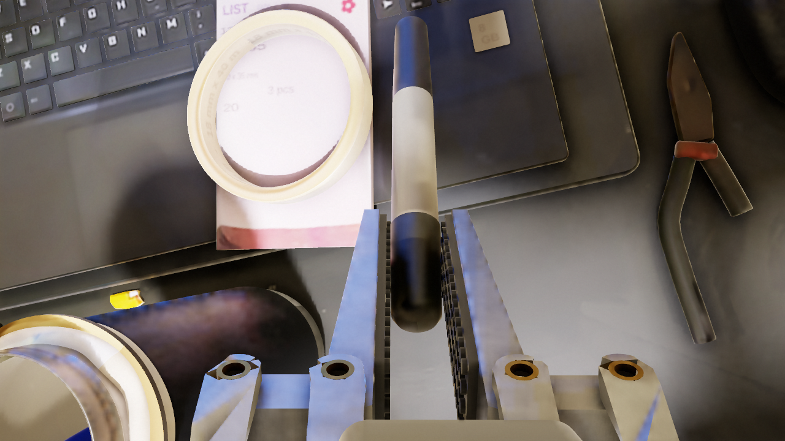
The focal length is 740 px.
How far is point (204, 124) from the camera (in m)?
0.38
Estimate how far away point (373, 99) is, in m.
0.39
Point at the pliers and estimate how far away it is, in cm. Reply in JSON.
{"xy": [688, 87], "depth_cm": 38.1}
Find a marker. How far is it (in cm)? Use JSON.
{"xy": [414, 57], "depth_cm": 26.9}
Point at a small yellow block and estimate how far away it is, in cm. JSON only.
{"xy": [134, 297], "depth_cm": 44.0}
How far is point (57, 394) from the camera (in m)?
0.29
